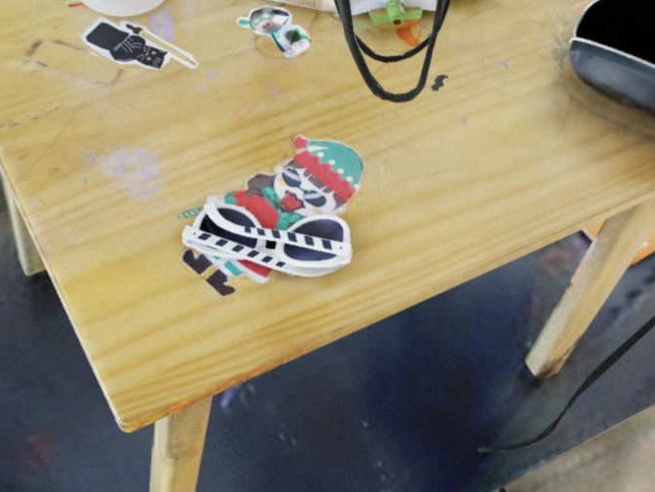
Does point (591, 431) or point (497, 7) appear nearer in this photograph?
point (497, 7)

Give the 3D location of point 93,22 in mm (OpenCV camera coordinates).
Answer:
(-195, -186, 824)

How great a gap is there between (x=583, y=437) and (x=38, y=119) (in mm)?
813

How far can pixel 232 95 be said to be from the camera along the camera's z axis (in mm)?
799

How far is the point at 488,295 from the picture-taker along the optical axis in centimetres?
135.2

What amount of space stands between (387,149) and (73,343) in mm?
625

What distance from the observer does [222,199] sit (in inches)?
29.39

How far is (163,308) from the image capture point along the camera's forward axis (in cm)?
69.4

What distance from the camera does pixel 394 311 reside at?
28.50 inches

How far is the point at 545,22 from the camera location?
2.888ft

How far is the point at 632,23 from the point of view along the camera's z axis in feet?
2.803

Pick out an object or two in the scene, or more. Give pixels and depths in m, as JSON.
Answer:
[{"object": "white sunglasses", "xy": [240, 228], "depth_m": 0.709}]

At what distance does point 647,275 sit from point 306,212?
2.630 ft

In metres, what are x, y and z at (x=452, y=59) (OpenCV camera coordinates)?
(0.107, -0.158, 0.845)

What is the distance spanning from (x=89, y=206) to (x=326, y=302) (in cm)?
19.0

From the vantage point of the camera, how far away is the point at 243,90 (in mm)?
804

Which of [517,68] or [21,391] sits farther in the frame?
[21,391]

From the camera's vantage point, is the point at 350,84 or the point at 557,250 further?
the point at 557,250
